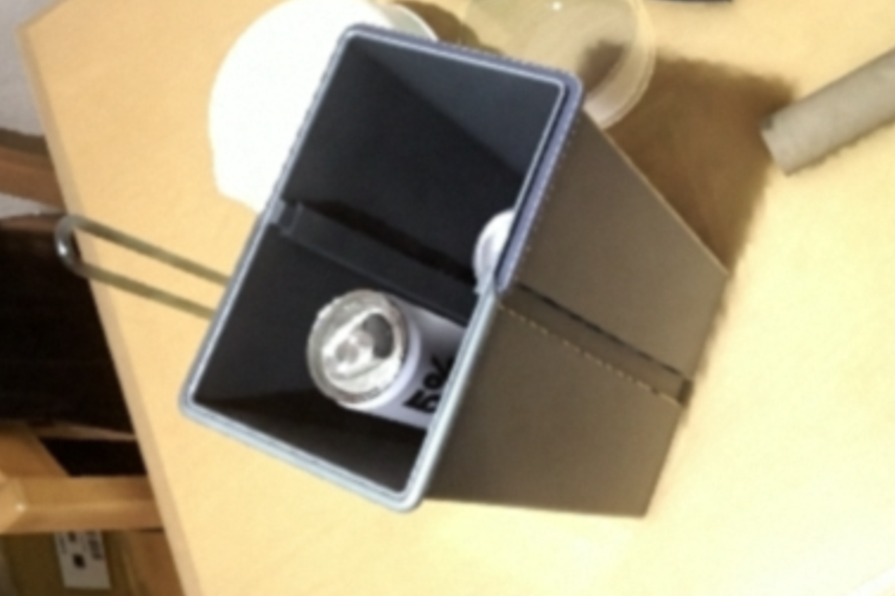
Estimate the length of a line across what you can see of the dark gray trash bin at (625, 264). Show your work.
Physical size ≈ 21.9 cm
Opposite edges: (388, 508), (578, 78)
Apparent size = √((578 - 388)² + (508 - 78)²) = 470 px
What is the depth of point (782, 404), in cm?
88.0
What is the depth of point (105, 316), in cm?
111.7
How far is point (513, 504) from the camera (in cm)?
68.0
